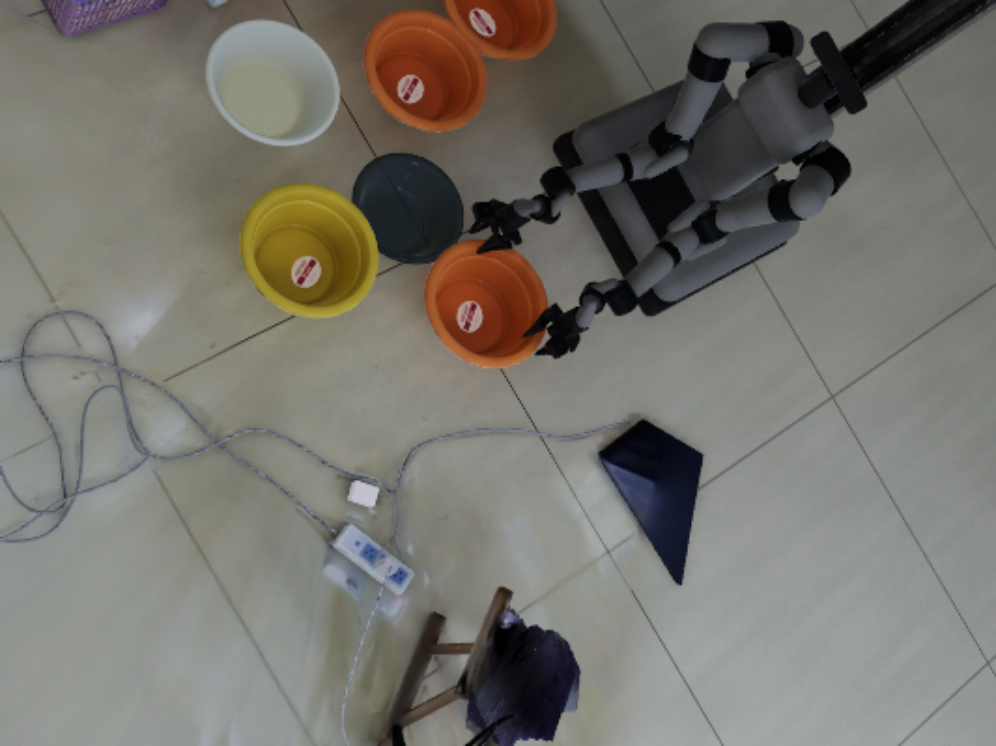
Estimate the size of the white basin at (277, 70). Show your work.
Actual size ~ 29.2 cm
Edges: (223, 33), (322, 132)
Size in the image = sqrt((322 - 223)**2 + (132 - 33)**2) = 140 px
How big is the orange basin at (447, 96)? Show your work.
Actual size ~ 30.0 cm
Edges: (376, 24), (471, 119)
Size in the image = sqrt((471 - 376)**2 + (119 - 24)**2) = 134 px
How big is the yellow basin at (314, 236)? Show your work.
Actual size ~ 29.8 cm
Edges: (239, 250), (377, 250)
Size in the image = 377 - 239 = 138 px
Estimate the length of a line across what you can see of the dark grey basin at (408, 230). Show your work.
Actual size ~ 25.8 cm
Edges: (383, 155), (436, 257)
Size in the image = sqrt((436 - 383)**2 + (257 - 155)**2) = 115 px
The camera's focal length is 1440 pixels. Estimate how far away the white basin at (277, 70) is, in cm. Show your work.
Distance = focal length * actual size / size in the image = 1440 * 29.2 / 140 = 300.3 cm
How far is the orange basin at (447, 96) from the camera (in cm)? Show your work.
Distance = focal length * actual size / size in the image = 1440 * 30.0 / 134 = 322.4 cm
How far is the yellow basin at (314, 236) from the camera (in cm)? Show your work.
Distance = focal length * actual size / size in the image = 1440 * 29.8 / 138 = 311.0 cm
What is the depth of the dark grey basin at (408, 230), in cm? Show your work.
Distance = focal length * actual size / size in the image = 1440 * 25.8 / 115 = 323.1 cm
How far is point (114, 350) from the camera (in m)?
2.91
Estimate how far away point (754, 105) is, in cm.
309.3
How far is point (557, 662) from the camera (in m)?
2.83
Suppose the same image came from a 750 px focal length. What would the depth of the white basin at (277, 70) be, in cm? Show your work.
Distance = focal length * actual size / size in the image = 750 * 29.2 / 140 = 156.4 cm
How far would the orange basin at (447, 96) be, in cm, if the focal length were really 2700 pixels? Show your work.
Distance = focal length * actual size / size in the image = 2700 * 30.0 / 134 = 604.5 cm
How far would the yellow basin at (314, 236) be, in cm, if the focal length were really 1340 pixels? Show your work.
Distance = focal length * actual size / size in the image = 1340 * 29.8 / 138 = 289.4 cm
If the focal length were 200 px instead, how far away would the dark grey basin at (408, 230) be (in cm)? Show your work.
Distance = focal length * actual size / size in the image = 200 * 25.8 / 115 = 44.9 cm
